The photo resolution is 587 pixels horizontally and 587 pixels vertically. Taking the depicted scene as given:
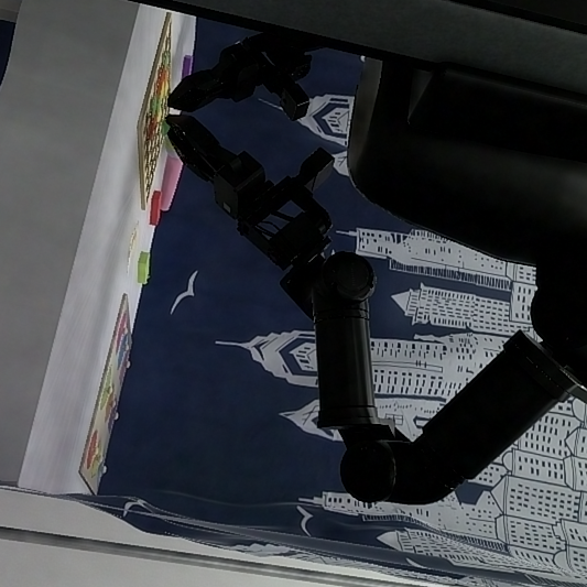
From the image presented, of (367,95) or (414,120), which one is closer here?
(414,120)

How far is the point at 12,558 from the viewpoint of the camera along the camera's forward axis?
1867mm

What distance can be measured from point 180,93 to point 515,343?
2.341ft

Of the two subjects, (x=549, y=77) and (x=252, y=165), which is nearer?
(x=549, y=77)

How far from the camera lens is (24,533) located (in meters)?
1.16

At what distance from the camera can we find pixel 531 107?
0.61m

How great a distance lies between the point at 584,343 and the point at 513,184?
17.9 centimetres

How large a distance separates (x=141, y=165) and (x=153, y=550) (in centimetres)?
70.4

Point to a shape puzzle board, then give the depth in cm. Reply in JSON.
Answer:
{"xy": [100, 416], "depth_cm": 96.9}

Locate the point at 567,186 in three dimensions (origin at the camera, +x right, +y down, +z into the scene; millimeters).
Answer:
(283, -110, 682)

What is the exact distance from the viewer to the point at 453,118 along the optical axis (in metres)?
0.64

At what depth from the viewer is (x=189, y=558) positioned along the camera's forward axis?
1190 millimetres

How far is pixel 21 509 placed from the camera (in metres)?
1.91

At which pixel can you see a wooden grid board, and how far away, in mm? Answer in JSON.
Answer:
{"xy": [147, 178], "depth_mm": 1038}

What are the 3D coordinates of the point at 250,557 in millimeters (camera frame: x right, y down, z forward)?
(-134, 826, 1981)

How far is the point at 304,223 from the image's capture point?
89.1cm

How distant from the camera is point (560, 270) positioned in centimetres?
71.6

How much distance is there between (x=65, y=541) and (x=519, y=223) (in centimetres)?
96.4

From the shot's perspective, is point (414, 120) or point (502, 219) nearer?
point (414, 120)
